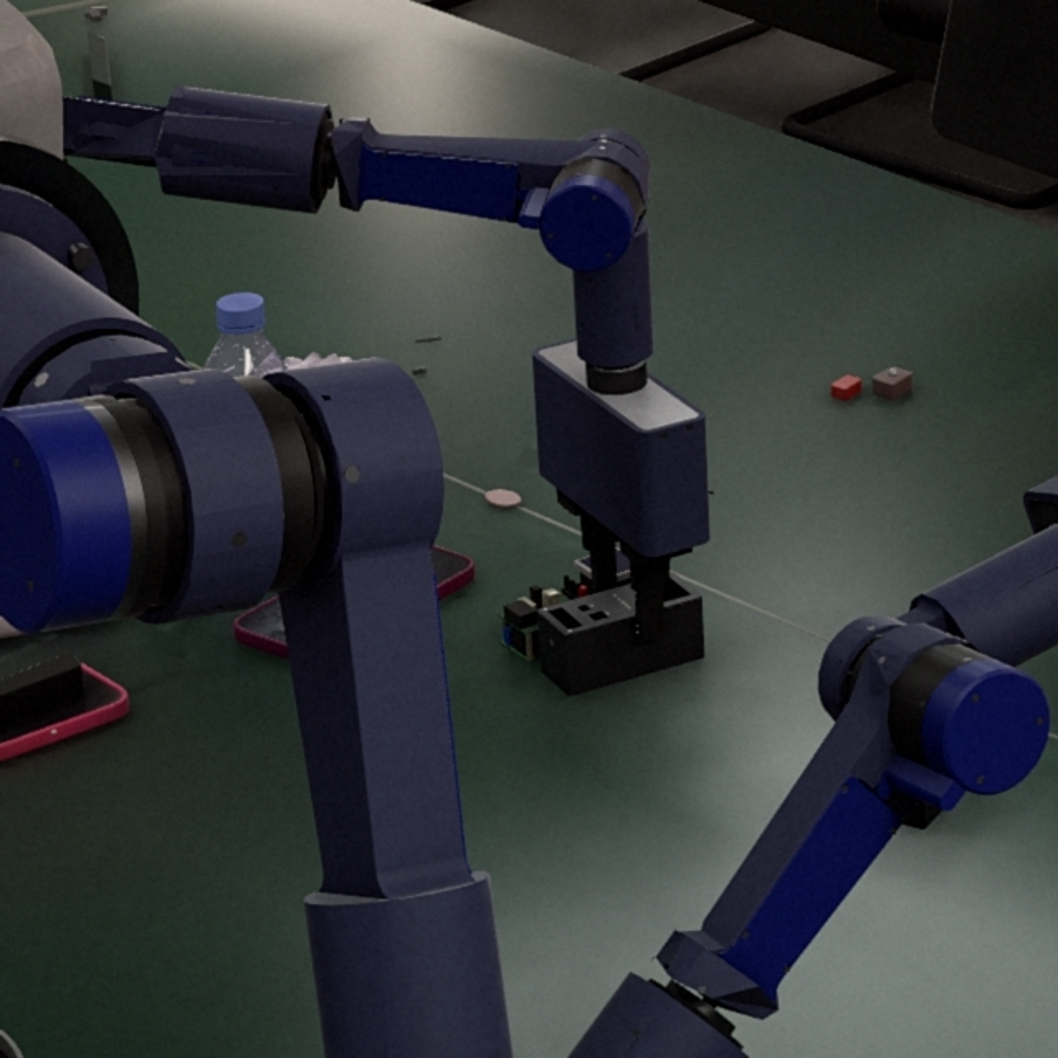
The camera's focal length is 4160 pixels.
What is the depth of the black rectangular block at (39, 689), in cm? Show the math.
True span ≈ 2.5 cm
Endpoints: (31, 668), (45, 705)
Apparent span = √((45 - 31)² + (705 - 668)²) = 40 px
Depth = focal length · true span / apparent span = 4160 · 2.5 / 40 = 260.0 cm
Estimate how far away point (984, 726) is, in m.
1.69
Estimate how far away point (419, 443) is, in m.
1.59
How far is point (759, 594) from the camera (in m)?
2.68
